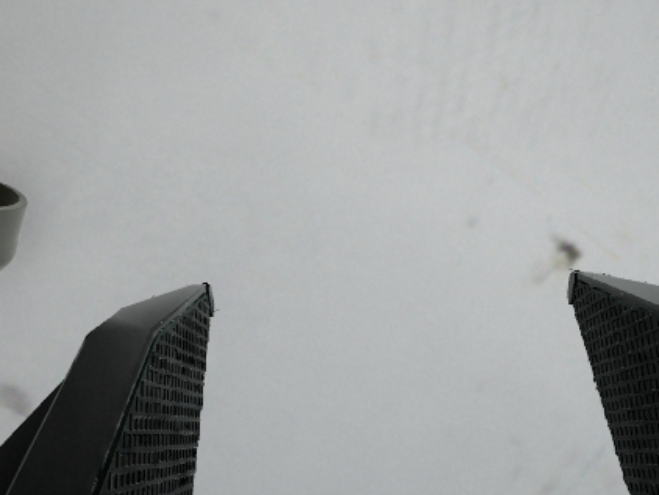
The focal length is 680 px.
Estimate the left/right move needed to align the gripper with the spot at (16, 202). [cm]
Around 7.9 centimetres left.
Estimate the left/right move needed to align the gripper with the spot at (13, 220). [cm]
Around 7.6 centimetres left.
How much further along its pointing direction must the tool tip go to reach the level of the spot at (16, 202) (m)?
0.051 metres along the approach axis.
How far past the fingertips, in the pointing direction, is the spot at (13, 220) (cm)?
Close to 4.1 centimetres.
